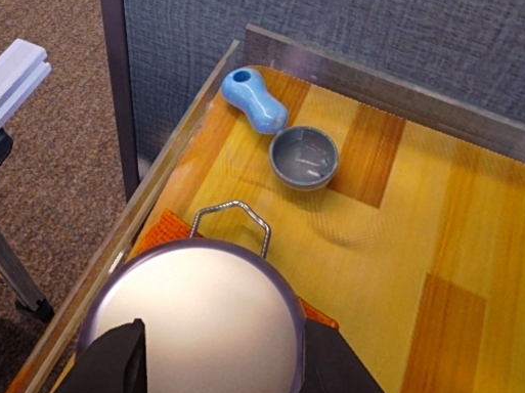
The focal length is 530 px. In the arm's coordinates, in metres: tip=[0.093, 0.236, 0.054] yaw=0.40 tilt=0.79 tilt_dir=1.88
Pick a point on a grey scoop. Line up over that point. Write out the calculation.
Grey scoop: at (312, 164)
Spot straight below the gripper: (221, 379)
Offset right in the image ≈ 0.046 m
Offset up in the image ≈ 0.113 m
Image right, in the arm's axes = (cos(yaw), sin(yaw)) = (cos(0.40), sin(0.40)) = (0.921, 0.389)
Image up, in the arm's axes = (-sin(yaw), cos(yaw)) = (-0.389, 0.921)
Move = offset right × image right + offset up × image up = 0.046 × (0.921, 0.389) + 0.113 × (-0.389, 0.921) = (-0.002, 0.122) m
New position = tip + move = (0.093, 0.236) + (-0.002, 0.122) = (0.091, 0.358) m
Distance to move = √((-0.002)² + 0.122²) = 0.122 m
Lined up before moving (within 0.02 m)? 0.122 ≥ 0.02, so no
